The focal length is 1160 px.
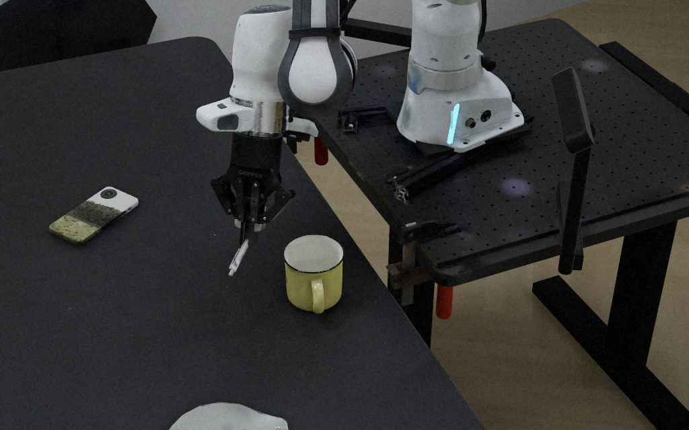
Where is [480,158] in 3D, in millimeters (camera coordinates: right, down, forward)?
(238, -99, 2025)

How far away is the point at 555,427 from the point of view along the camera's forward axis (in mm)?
2594

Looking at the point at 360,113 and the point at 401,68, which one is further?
the point at 401,68

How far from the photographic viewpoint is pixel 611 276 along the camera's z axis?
3.023 m

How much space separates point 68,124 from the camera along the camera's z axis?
2.230 m

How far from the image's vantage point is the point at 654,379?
8.764ft

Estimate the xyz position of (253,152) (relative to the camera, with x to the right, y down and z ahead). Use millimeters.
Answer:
(-132, -90, 1675)

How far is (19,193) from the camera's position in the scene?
2.045 meters

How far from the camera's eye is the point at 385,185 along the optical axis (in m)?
1.966

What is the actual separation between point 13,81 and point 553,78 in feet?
3.948

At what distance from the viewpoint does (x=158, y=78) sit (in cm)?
237.6

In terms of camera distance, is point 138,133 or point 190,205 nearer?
point 190,205

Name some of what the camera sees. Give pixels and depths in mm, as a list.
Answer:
- yellow enamel mug [317, 256]: 1829 mm

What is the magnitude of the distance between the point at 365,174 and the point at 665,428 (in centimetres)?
103.0

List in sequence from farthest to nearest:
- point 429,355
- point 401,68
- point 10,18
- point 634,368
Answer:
1. point 10,18
2. point 634,368
3. point 401,68
4. point 429,355

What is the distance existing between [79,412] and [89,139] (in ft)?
2.345

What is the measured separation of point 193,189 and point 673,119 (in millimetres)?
891

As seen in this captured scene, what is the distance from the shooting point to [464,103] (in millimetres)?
1958
